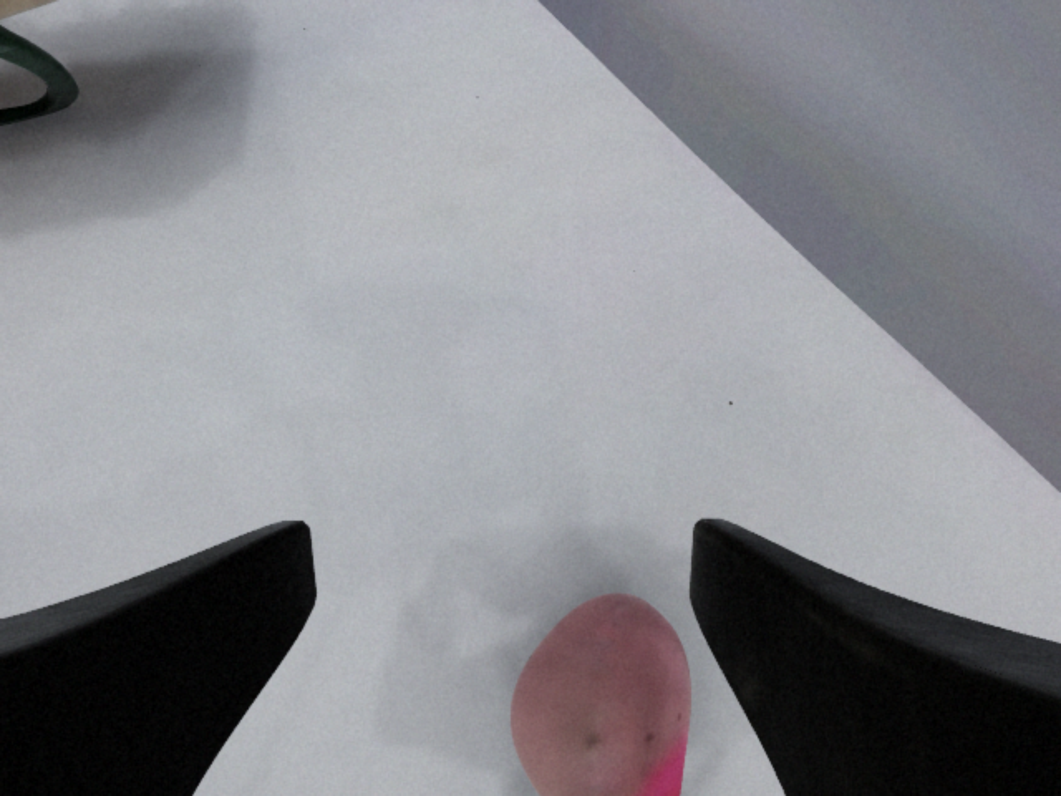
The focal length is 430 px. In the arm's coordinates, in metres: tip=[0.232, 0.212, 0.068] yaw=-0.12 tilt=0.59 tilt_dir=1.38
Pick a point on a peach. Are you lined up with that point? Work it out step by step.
Peach: pixel (624, 717)
Going straight down, the gripper lands at: (506, 573)
Offset right in the image ≈ 0.034 m
Offset up in the image ≈ -0.039 m
Image right, in the arm's axes = (cos(yaw), sin(yaw)) = (cos(-0.12), sin(-0.12)) = (0.993, -0.120)
Image up, in the arm's axes = (-sin(yaw), cos(yaw)) = (0.120, 0.993)
Move = offset right × image right + offset up × image up = 0.034 × (0.993, -0.120) + (-0.039) × (0.120, 0.993) = (0.029, -0.043) m
New position = tip + move = (0.232, 0.212) + (0.029, -0.043) = (0.261, 0.169) m
Length of the move = √(0.029² + (-0.043)²) = 0.052 m
Lined up (within 0.02 m)? 0.052 ≥ 0.02, so no
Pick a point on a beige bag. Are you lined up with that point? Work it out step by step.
Beige bag: pixel (45, 70)
Going straight down, the gripper lands at: (506, 573)
Offset right in the image ≈ -0.269 m
Offset up in the image ≈ 0.265 m
Image right, in the arm's axes = (cos(yaw), sin(yaw)) = (cos(-0.12), sin(-0.12)) = (0.993, -0.120)
Image up, in the arm's axes = (-sin(yaw), cos(yaw)) = (0.120, 0.993)
Move = offset right × image right + offset up × image up = -0.269 × (0.993, -0.120) + 0.265 × (0.120, 0.993) = (-0.235, 0.295) m
New position = tip + move = (0.232, 0.212) + (-0.235, 0.295) = (-0.003, 0.507) m
Length of the move = √((-0.235)² + 0.295²) = 0.377 m
Lined up (within 0.02 m)? 0.377 ≥ 0.02, so no
